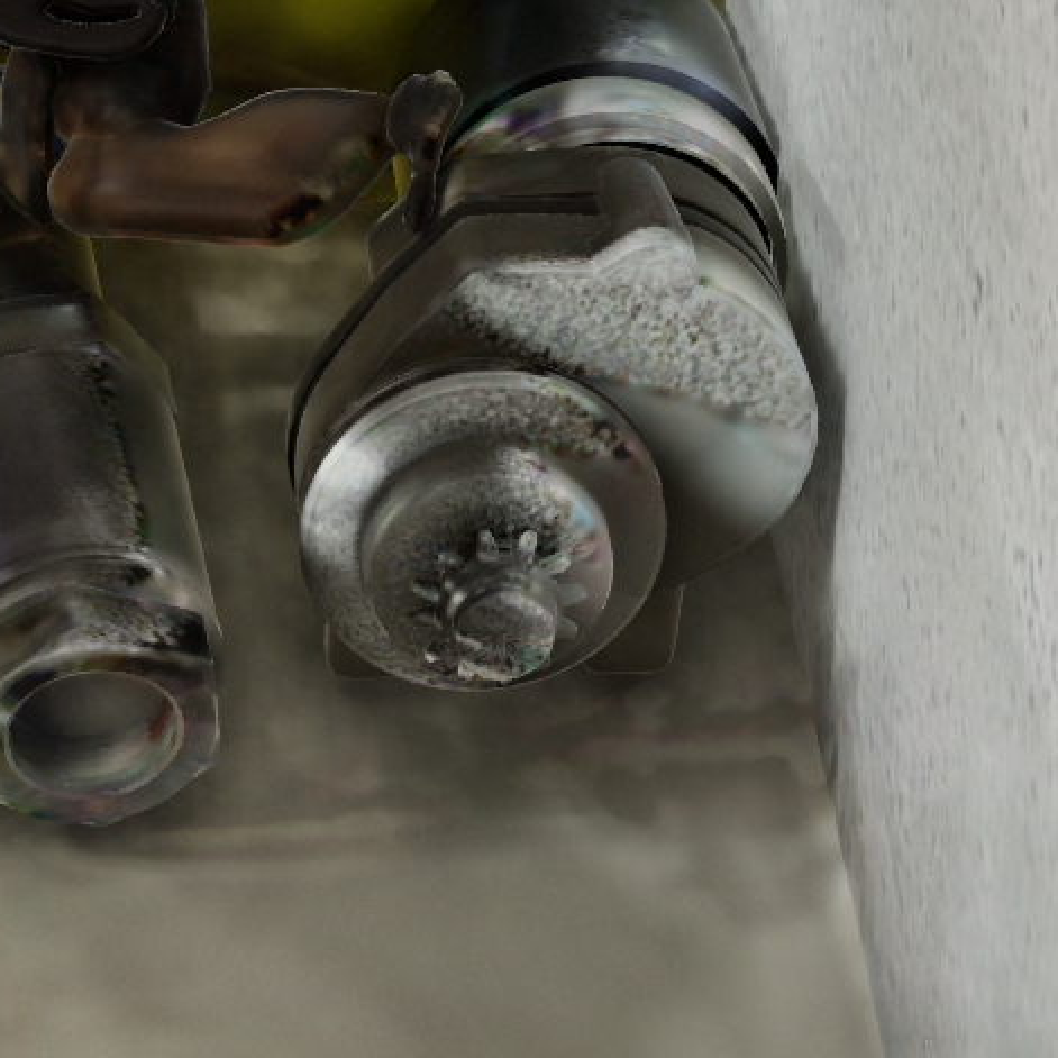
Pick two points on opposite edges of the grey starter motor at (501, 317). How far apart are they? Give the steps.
Actual size: about 7.1 cm
Edges: (328, 336), (786, 286)
Size in pixels = sqrt((786 - 328)^2 + (336 - 286)^2) = 461 px
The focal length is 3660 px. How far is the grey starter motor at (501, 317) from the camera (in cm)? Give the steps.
Depth = focal length * actual size / size in pixels = 3660 * 7.1 / 461 = 56.4 cm
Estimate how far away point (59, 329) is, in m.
0.59
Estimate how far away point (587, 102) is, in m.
0.59
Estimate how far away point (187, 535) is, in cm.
57.2
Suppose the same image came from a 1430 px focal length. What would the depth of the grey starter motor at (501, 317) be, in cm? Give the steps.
Depth = focal length * actual size / size in pixels = 1430 * 7.1 / 461 = 22.0 cm
